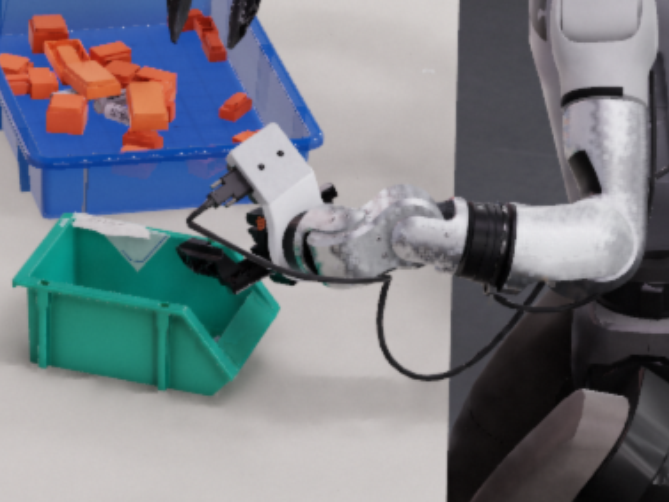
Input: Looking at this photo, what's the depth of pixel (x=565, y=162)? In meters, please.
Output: 4.31
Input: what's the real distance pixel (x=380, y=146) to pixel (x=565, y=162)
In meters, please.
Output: 0.29
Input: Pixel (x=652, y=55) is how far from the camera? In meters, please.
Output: 4.15
